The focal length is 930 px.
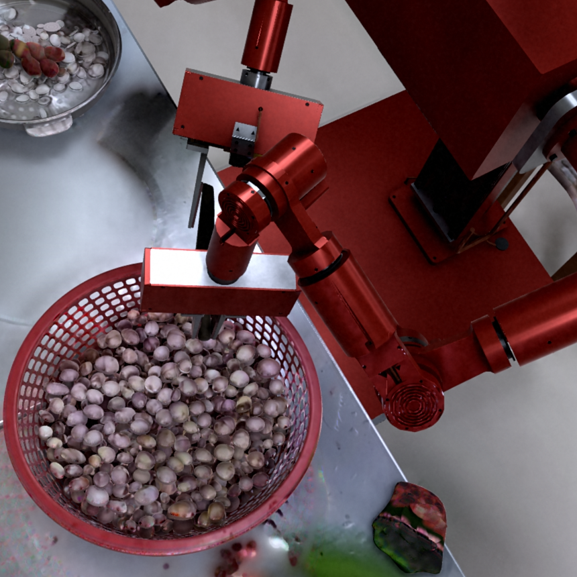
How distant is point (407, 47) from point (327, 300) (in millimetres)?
414

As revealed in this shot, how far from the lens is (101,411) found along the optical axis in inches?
46.41

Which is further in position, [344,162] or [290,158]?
[344,162]

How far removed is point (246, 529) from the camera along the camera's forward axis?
1089 mm

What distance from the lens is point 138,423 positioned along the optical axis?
1153 millimetres

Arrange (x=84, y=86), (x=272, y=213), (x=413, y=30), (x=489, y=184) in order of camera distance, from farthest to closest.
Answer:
(x=489, y=184) > (x=84, y=86) > (x=413, y=30) > (x=272, y=213)

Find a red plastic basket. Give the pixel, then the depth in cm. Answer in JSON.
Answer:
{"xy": [17, 455], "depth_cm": 109.9}

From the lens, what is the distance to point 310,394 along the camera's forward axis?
116.8 centimetres

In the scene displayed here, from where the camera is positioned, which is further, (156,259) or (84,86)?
(84,86)

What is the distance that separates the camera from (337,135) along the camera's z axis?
6.159 ft

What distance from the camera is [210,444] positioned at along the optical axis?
46.85 inches

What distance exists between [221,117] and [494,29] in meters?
0.318

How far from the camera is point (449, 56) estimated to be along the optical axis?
3.457 feet

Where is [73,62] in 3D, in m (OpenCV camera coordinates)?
(-0.335, -0.353, 1.446)

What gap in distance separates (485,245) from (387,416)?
0.967 meters

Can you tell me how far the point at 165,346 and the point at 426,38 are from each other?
20.43 inches

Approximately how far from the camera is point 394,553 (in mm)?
1232

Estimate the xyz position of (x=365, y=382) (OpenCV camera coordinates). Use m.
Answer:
(0.142, 0.171, 1.690)
